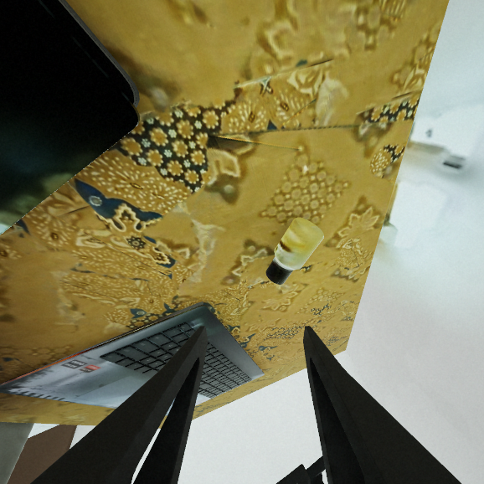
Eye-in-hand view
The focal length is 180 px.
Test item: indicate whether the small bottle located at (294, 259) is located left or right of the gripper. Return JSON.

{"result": "right"}

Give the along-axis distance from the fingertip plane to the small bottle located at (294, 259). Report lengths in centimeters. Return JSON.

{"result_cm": 6.9}

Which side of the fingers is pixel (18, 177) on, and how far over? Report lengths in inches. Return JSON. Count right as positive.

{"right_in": -4.5}

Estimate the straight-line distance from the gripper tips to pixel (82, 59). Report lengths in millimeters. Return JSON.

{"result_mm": 150}

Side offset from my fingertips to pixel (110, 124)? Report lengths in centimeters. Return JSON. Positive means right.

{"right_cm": -6.8}

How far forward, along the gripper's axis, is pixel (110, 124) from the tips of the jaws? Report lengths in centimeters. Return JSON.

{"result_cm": 2.3}

